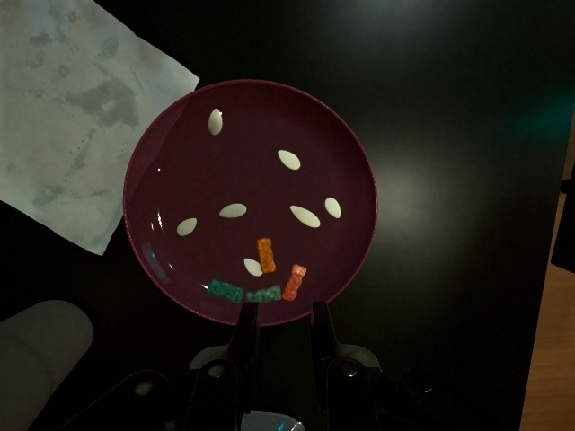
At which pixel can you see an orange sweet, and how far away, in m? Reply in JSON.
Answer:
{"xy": [263, 252], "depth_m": 0.223}

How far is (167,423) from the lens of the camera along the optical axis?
0.235 feet

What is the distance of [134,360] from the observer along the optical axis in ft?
0.829

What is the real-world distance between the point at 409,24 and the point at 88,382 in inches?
15.92

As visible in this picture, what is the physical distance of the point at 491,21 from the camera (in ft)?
0.653

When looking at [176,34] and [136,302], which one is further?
[136,302]

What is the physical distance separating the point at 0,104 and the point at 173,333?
21.9 centimetres

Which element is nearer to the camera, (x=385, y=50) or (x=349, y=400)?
(x=349, y=400)

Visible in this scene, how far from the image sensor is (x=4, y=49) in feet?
0.628

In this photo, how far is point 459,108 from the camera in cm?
21.2

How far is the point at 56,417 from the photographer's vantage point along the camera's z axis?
26.4 cm

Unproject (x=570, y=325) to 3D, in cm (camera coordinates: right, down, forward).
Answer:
(111.1, 43.3, 108.3)

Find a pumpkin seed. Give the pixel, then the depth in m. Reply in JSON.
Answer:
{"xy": [234, 209], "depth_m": 0.218}

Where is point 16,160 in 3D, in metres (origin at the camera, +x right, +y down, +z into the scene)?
(-0.205, -0.042, 0.208)

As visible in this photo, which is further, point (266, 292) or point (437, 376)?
point (266, 292)

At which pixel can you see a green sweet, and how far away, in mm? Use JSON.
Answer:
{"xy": [275, 293], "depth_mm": 229}

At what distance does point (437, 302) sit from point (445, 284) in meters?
0.018

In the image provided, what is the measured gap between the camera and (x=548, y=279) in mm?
1034

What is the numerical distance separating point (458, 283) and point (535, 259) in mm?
70

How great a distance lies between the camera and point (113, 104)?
20.2 centimetres
